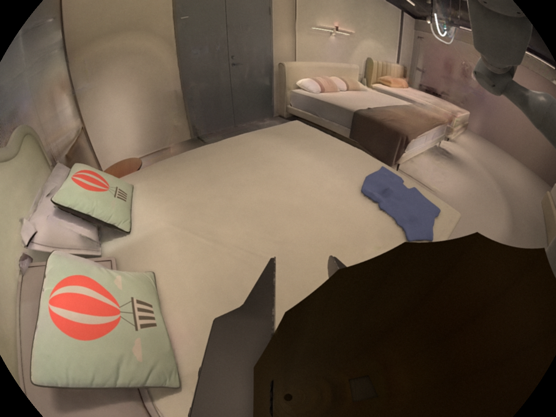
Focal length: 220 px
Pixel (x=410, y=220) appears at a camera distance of 0.860m.
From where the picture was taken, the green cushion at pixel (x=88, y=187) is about 0.724m away.
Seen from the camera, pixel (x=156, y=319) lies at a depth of 0.505m.
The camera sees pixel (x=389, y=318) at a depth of 0.021m.
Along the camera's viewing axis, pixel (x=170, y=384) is 0.384m out.
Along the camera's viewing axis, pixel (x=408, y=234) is 0.798m out.
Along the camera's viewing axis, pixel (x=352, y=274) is 0.017m out.
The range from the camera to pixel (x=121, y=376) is 0.307m.
